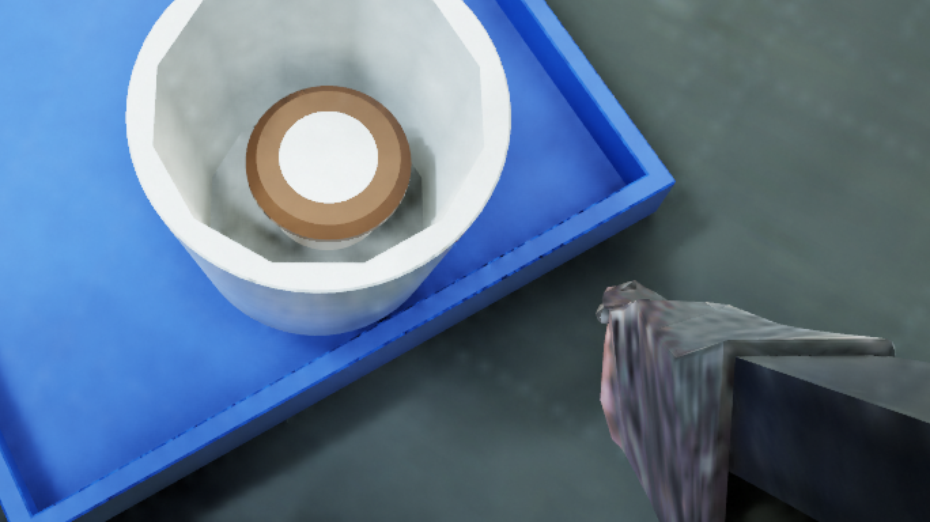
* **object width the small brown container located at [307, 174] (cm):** 2.2
